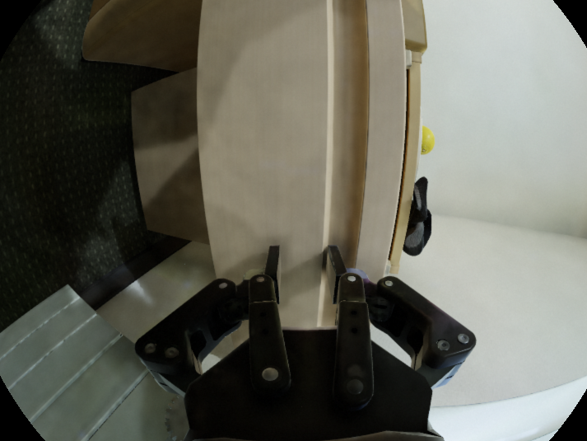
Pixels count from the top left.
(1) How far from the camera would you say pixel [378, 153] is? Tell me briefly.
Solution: In camera coordinates, pixel [378, 153] has a depth of 12 centimetres.
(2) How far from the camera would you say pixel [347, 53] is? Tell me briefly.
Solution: In camera coordinates, pixel [347, 53] has a depth of 11 centimetres.
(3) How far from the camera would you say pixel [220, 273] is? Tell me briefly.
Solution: In camera coordinates, pixel [220, 273] has a depth of 19 centimetres.
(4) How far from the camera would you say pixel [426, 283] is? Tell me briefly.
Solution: In camera coordinates, pixel [426, 283] has a depth of 51 centimetres.
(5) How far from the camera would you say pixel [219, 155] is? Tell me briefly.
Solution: In camera coordinates, pixel [219, 155] has a depth of 15 centimetres.
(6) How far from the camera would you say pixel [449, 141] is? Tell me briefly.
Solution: In camera coordinates, pixel [449, 141] has a depth of 86 centimetres.
